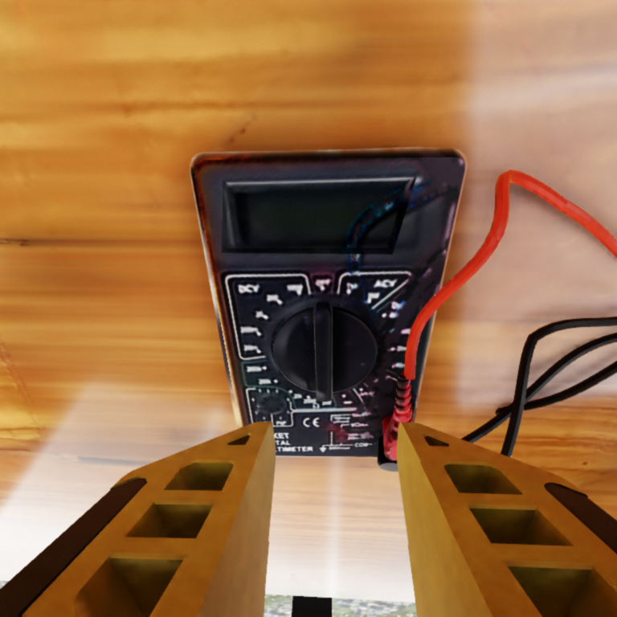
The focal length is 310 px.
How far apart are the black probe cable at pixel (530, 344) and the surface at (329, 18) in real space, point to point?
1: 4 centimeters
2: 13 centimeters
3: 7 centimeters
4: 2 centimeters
2

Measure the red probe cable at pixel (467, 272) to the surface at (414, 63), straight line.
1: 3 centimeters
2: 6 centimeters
2

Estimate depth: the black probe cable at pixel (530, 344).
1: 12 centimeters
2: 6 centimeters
1

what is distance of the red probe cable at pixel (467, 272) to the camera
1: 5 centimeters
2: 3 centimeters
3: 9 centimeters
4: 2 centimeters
3

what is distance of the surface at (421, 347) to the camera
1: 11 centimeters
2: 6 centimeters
1

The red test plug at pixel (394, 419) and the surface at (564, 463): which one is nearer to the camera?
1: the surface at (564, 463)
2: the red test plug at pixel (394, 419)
2

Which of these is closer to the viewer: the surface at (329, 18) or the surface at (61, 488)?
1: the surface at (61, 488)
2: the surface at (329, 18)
2

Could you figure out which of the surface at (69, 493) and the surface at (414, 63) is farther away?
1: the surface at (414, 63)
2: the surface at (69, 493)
2

